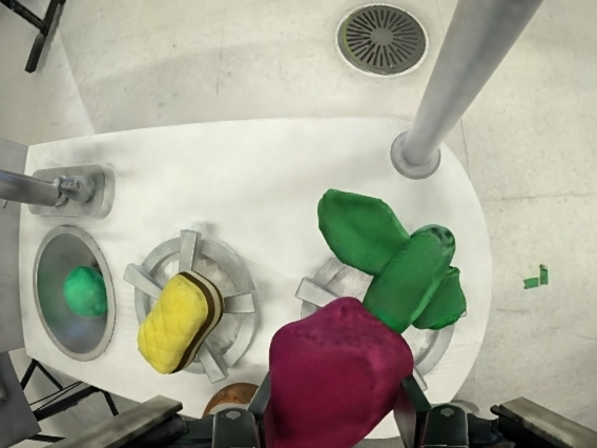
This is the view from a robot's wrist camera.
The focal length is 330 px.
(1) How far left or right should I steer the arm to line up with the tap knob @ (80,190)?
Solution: left: 26.1 cm
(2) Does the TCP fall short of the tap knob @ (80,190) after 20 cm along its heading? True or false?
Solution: false
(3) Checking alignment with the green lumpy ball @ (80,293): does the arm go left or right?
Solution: left
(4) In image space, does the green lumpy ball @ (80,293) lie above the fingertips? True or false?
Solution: true
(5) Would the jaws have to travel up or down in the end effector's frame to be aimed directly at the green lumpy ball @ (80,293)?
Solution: down
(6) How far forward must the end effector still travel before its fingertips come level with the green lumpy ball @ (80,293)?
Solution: 18.0 cm
